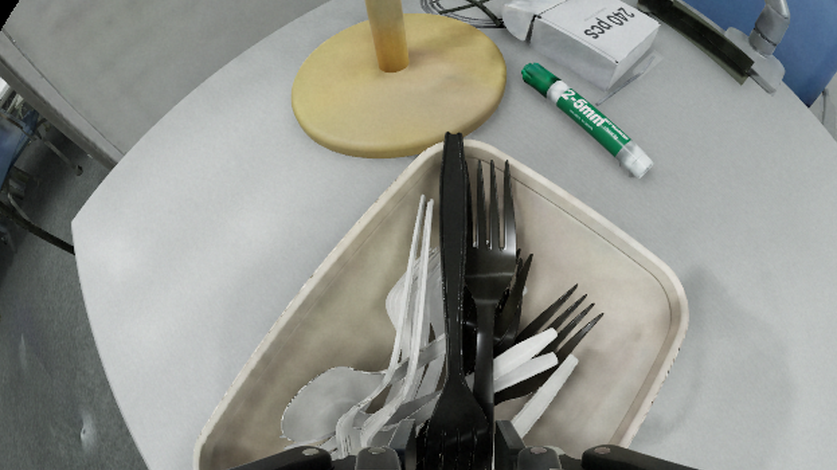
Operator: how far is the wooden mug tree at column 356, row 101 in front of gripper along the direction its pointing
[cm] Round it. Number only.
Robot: 6
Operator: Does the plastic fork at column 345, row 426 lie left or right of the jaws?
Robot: left
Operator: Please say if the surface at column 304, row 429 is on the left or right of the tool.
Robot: left
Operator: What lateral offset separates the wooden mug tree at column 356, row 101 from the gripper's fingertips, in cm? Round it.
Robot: left: 7
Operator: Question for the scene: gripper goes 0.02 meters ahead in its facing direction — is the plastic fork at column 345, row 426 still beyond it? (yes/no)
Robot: No.
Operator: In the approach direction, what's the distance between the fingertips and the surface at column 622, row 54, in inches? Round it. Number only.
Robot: 2
